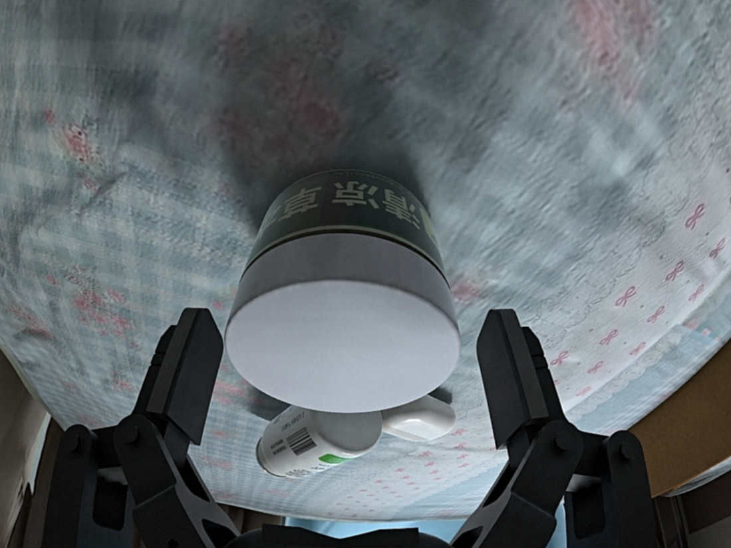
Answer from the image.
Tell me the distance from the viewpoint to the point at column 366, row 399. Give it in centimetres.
~11.1 centimetres
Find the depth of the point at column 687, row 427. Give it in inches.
~9.4 inches
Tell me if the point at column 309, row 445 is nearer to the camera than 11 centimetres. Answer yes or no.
no
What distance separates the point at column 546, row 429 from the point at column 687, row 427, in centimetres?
~37.0 centimetres
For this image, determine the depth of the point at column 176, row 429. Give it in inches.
~3.0 inches
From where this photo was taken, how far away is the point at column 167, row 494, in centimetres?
~5.3 centimetres
